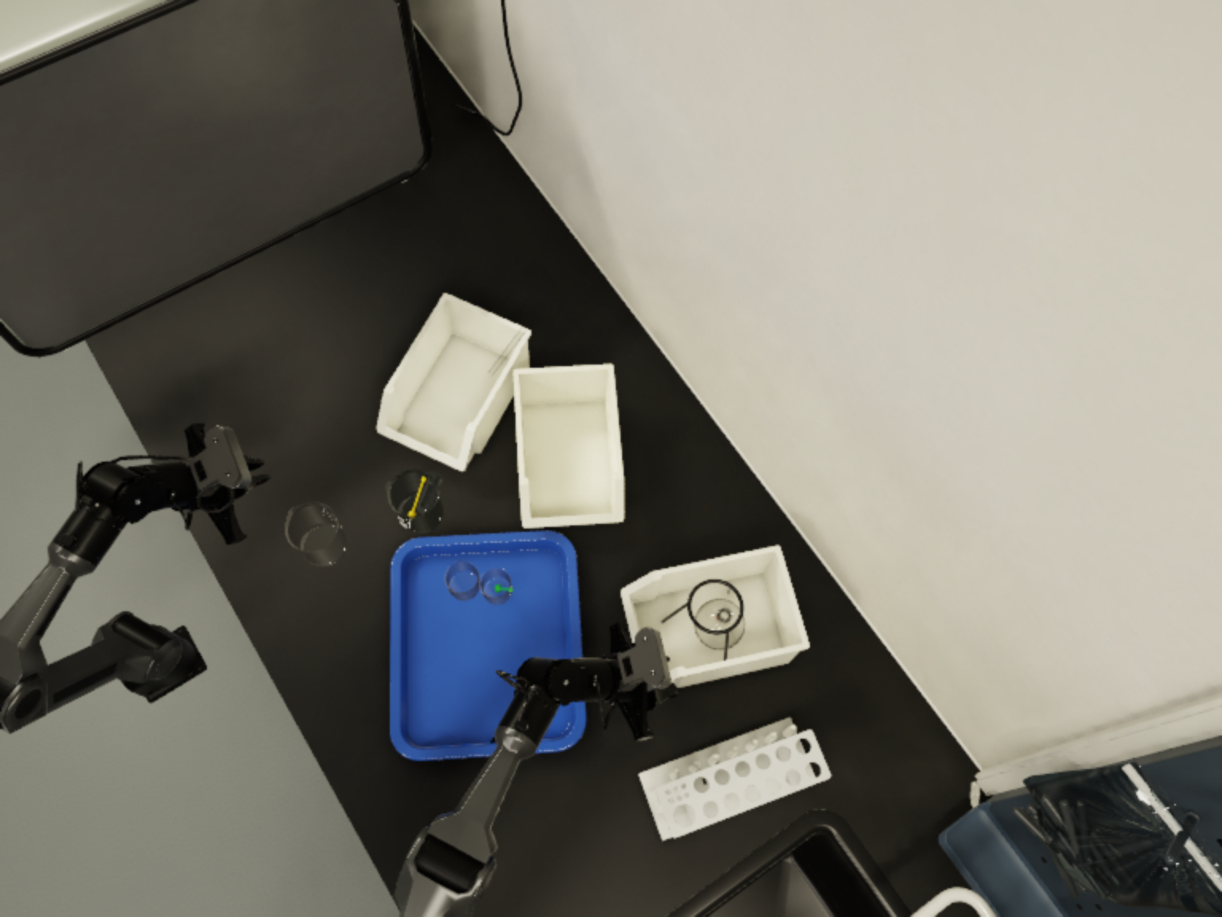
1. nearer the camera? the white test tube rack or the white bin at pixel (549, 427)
The white test tube rack
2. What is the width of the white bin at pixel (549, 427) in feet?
Approx. 0.5 ft
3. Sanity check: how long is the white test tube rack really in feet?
Approx. 0.8 ft
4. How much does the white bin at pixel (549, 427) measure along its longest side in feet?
Approx. 0.8 ft
